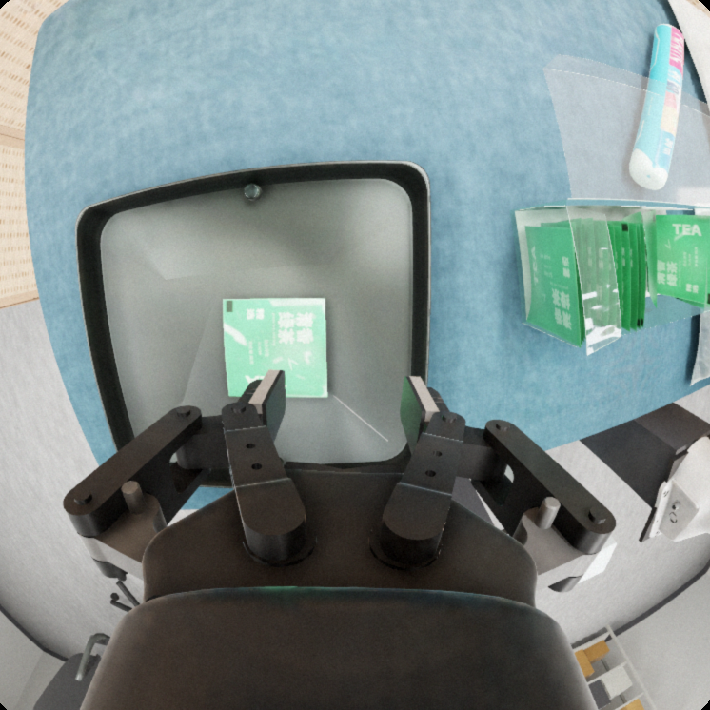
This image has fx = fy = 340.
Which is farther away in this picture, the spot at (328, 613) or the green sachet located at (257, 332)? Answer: the green sachet located at (257, 332)
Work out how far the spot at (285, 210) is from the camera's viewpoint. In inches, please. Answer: roughly 9.9 in
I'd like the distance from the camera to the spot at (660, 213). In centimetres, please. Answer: roughly 26.3 cm
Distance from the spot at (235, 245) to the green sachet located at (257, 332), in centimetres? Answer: roughly 7.6 cm
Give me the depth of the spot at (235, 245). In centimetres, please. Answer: roughly 26.1 cm
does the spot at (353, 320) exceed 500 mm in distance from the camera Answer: no
